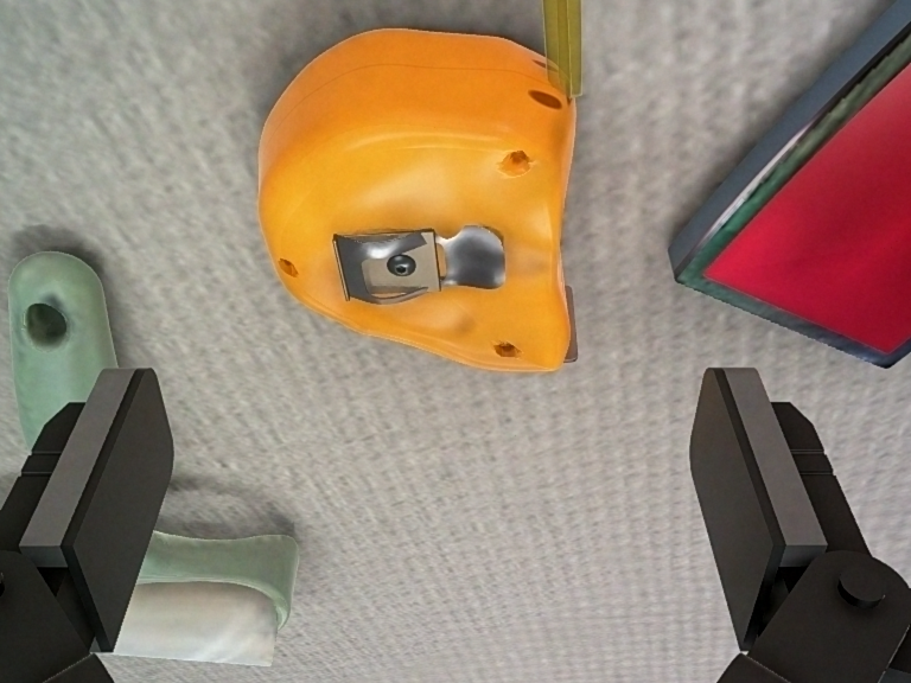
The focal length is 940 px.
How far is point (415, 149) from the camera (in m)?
0.173
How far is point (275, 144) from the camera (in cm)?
18.6
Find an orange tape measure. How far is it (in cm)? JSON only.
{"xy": [450, 229], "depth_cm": 18.5}
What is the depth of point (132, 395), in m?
0.136
